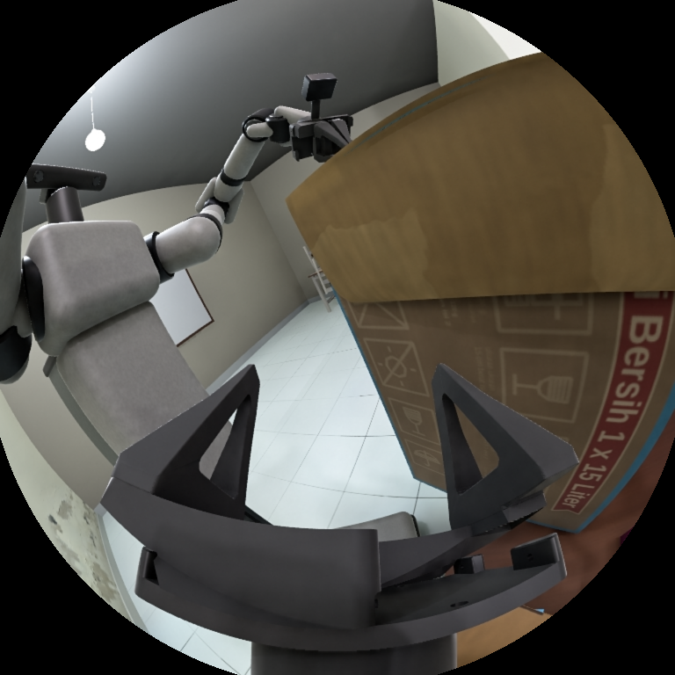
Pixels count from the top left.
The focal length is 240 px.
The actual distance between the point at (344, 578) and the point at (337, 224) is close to eighteen centimetres.
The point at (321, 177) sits fifteen centimetres from the camera.
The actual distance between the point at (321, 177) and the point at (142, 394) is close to twenty-nine centimetres.
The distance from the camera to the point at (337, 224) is sixteen centimetres.
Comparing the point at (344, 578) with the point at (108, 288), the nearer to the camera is the point at (344, 578).
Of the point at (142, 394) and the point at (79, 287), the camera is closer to the point at (79, 287).
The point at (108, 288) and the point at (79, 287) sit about four centimetres from each other.
